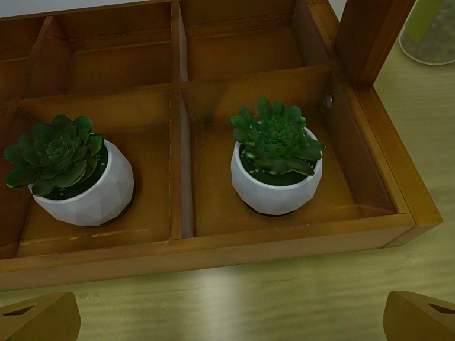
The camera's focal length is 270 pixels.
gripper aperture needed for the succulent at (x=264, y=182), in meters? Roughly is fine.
0.05 m
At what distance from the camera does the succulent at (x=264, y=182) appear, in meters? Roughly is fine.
0.16 m
